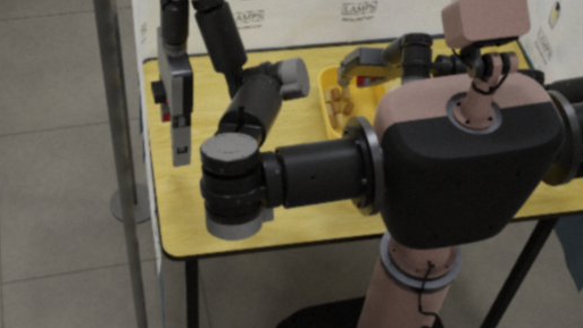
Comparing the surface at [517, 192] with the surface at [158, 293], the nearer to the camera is the surface at [517, 192].
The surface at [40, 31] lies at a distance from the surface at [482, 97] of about 236 cm.
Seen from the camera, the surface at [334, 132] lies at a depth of 196 cm.
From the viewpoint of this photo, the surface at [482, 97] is 129 cm away.
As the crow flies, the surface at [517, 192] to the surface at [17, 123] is 205 cm.
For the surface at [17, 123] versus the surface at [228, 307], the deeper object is the surface at [17, 123].
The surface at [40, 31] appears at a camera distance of 324 cm.
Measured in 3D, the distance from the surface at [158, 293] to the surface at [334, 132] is 92 cm.
